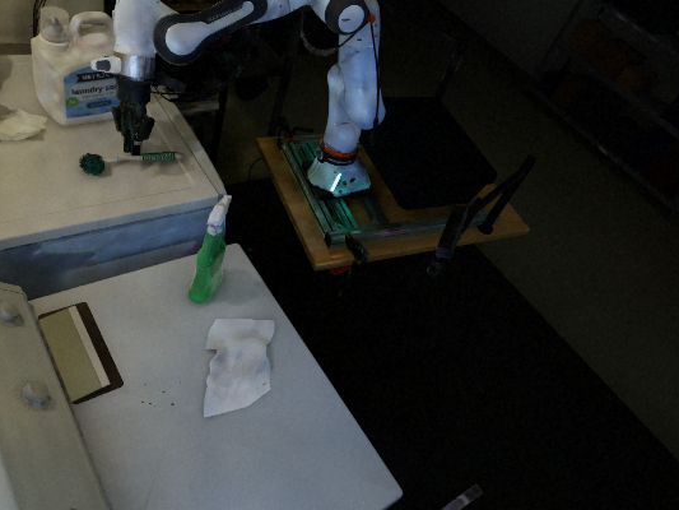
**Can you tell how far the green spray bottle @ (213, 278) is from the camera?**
1.25 m

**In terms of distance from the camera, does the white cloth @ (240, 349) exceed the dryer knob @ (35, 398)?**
yes

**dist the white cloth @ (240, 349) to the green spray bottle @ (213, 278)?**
0.18 m

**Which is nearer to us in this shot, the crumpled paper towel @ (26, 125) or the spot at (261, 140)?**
the crumpled paper towel @ (26, 125)

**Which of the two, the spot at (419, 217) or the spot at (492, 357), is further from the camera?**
the spot at (492, 357)

